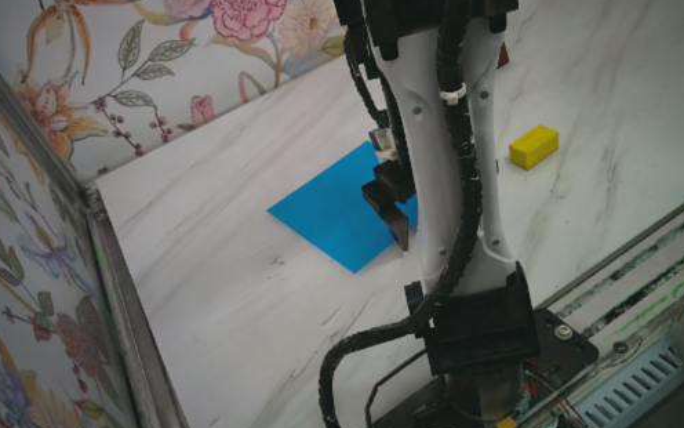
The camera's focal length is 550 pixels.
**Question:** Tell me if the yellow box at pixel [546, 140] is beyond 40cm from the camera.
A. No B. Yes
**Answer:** B.

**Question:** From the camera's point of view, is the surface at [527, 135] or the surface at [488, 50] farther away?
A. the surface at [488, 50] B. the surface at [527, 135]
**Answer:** B.

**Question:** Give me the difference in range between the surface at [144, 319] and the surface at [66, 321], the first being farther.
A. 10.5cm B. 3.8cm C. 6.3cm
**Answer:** A.

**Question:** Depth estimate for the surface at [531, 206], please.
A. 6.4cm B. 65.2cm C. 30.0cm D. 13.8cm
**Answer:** B.

